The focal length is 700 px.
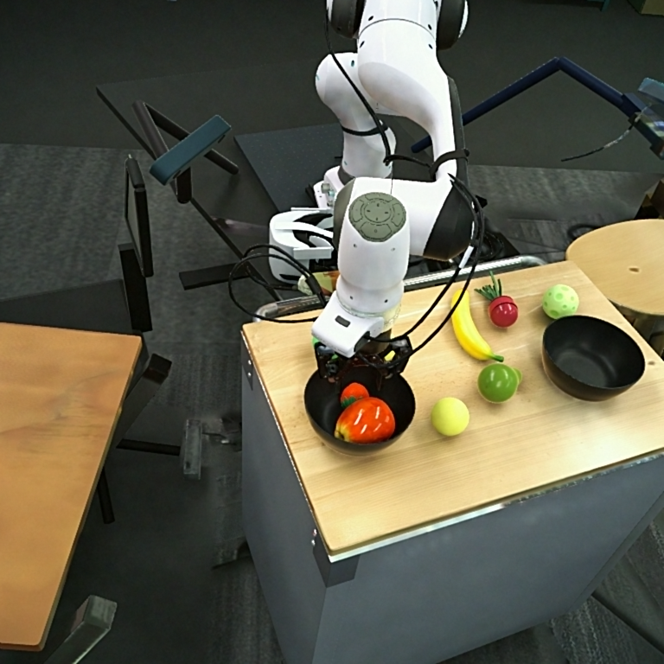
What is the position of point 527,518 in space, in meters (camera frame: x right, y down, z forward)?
(0.315, 0.300, 1.123)

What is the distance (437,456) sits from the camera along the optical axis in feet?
3.541

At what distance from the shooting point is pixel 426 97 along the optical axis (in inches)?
36.79

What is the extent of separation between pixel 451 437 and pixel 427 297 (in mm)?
323

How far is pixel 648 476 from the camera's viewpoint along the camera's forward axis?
1.191 m

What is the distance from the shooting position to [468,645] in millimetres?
1553

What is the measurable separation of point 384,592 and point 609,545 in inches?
21.40

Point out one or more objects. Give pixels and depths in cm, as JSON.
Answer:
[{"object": "light green cratered ball", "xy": [564, 296], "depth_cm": 127.9}, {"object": "green toy pear", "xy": [496, 377], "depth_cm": 112.4}, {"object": "yellow banana", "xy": [482, 347], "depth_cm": 121.1}, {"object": "black bowl", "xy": [599, 364], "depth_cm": 124.2}, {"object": "red radish", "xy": [504, 319], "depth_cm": 126.0}]

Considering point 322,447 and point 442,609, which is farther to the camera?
point 442,609

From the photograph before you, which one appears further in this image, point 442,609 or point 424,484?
point 442,609

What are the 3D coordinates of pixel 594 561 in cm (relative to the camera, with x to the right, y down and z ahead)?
(54.1, 47.4, 144.1)

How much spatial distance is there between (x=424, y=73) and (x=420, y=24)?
0.073 meters

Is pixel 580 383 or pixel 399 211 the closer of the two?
pixel 399 211

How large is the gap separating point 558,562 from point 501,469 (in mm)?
410

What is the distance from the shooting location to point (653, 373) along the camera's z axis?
1.245 metres

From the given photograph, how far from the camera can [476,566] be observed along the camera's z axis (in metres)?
1.200

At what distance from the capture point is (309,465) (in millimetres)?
1046

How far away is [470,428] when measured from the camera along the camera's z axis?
1.123 meters
